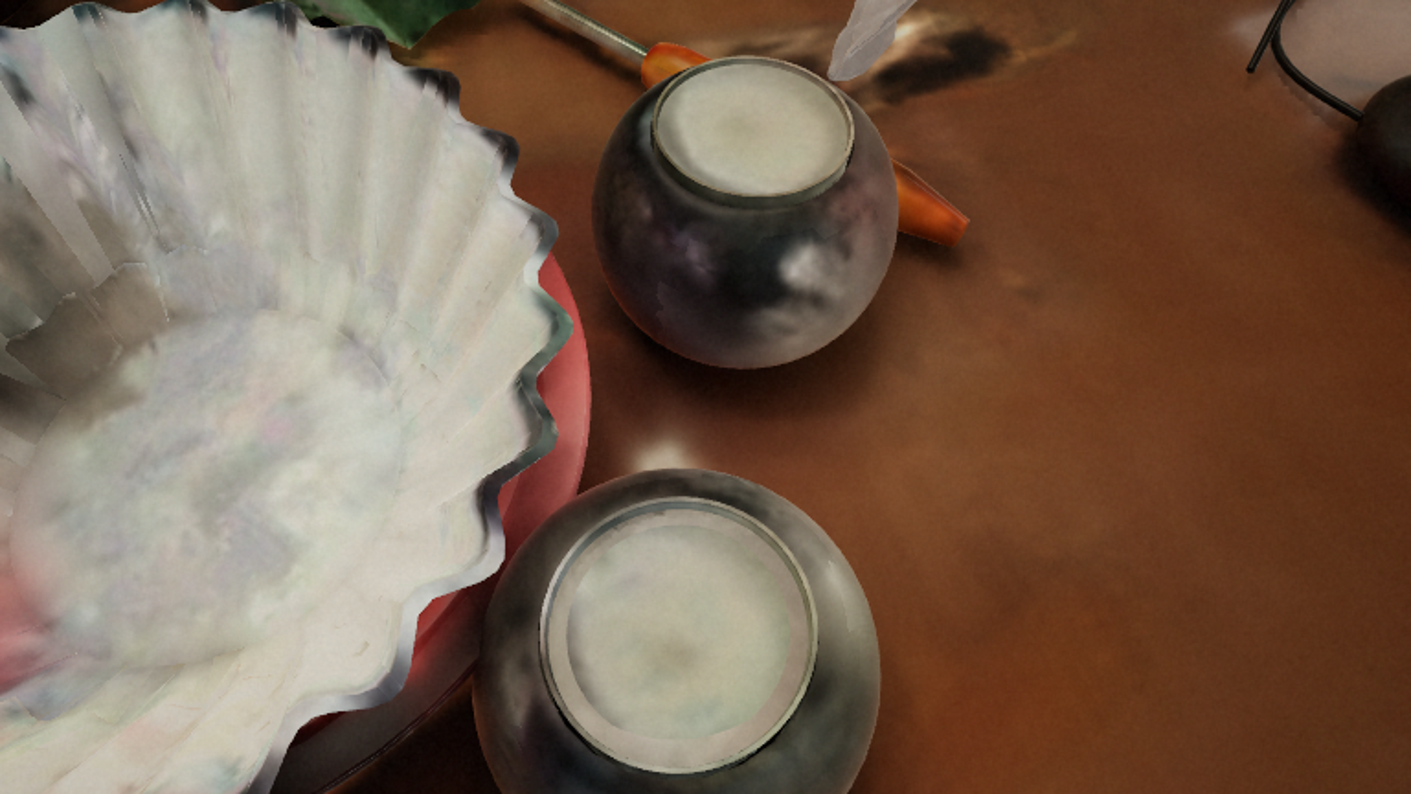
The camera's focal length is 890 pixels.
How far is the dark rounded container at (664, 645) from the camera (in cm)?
12.8
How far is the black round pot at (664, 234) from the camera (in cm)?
18.9
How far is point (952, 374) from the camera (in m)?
0.221
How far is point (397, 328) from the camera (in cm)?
18.7
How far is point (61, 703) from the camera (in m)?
0.148
